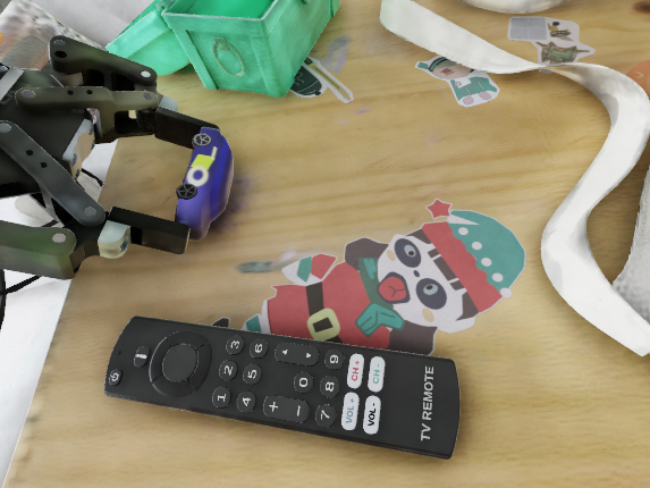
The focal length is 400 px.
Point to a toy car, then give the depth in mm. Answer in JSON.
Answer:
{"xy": [207, 171], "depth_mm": 219}

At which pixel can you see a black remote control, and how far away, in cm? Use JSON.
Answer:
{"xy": [361, 378], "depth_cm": 16.1}

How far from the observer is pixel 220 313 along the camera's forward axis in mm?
205

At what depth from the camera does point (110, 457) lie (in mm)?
174

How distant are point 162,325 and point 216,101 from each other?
18.7cm

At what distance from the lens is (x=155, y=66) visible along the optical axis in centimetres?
31.9

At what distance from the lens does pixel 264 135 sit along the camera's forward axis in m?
0.27

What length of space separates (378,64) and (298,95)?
0.07 meters

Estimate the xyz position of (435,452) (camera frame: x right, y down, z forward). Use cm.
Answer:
(4.1, 7.8, 14.7)

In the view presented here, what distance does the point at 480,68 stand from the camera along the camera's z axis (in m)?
0.27

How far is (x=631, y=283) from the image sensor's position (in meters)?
0.16

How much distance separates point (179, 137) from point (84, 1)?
1.40 metres

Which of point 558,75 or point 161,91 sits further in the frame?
point 161,91

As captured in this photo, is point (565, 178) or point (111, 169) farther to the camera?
point (111, 169)

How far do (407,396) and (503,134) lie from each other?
17.3 centimetres

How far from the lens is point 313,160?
0.836 ft

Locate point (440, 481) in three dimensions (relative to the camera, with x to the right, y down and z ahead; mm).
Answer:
(45, 92, 152)

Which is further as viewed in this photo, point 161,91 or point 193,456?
point 161,91

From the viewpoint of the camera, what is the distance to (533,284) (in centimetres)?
19.0
